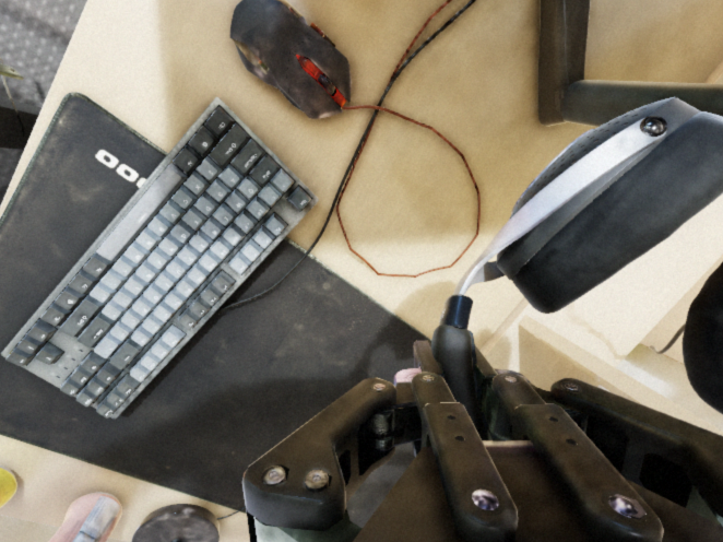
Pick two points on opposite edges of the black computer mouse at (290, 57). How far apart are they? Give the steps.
Real size: about 6.6 cm
Endpoints: (268, 84), (316, 26)
Size in the image = sqrt((316 - 268)^2 + (84 - 26)^2) = 75 px
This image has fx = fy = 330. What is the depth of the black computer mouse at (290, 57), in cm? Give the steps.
Depth = focal length * real size / size in the image = 330 * 6.6 / 75 = 29.0 cm
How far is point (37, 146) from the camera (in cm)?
31.0
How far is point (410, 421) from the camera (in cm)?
11.5
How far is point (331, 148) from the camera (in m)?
0.363
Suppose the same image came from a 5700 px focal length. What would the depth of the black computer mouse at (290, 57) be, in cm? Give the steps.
Depth = focal length * real size / size in the image = 5700 * 6.6 / 75 = 501.6 cm
